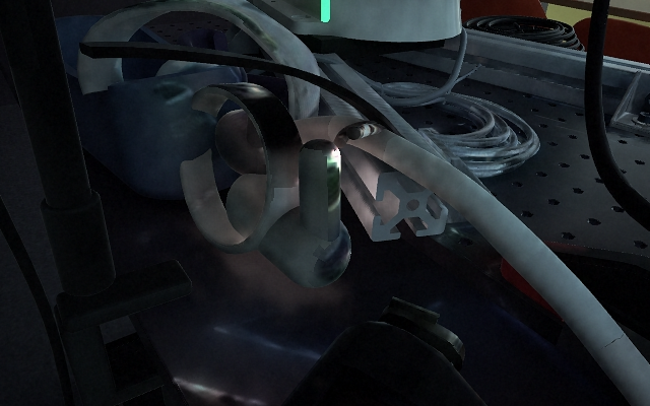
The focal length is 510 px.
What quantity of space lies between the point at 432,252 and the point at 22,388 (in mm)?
1203

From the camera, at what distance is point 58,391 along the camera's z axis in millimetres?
1132

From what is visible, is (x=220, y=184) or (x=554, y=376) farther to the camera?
(x=220, y=184)

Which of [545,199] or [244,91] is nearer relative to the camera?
[244,91]

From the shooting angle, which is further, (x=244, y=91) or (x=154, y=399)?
(x=154, y=399)

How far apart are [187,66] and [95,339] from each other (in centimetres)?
14.7

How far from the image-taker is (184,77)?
0.261 m

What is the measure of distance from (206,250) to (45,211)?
92 millimetres

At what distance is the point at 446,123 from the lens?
0.398 meters

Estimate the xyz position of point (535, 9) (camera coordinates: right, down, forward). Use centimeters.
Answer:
(69.2, -63.5, 166.5)

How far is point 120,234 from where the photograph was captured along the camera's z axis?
0.894 ft

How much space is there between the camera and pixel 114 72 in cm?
26.3

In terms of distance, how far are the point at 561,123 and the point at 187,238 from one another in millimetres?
308

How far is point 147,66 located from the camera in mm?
391

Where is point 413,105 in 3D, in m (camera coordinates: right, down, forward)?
(0.068, -0.075, 0.389)

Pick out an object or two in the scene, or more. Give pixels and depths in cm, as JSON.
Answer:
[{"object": "coiled grey cable", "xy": [506, 165], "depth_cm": 32.0}]

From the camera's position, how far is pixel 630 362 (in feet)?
0.581

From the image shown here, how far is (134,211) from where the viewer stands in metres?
0.293
